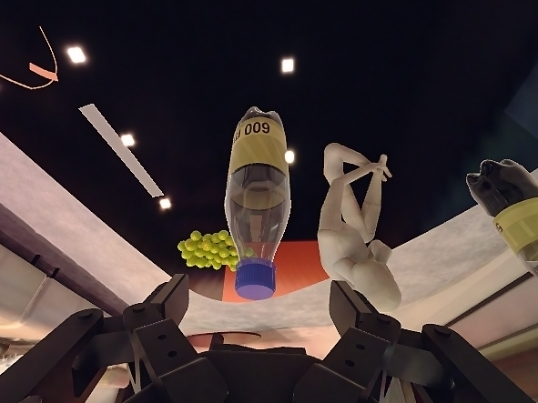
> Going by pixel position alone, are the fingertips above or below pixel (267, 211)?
below
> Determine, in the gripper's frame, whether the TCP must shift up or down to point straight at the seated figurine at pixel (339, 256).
down
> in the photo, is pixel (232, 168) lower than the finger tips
no
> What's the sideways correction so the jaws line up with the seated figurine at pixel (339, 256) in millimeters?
right 92 mm
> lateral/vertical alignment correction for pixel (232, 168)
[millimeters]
left 26 mm, up 75 mm
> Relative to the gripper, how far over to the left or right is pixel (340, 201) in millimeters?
right 97 mm
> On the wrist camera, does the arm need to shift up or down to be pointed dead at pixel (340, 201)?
up
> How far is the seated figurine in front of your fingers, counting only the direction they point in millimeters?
136 mm
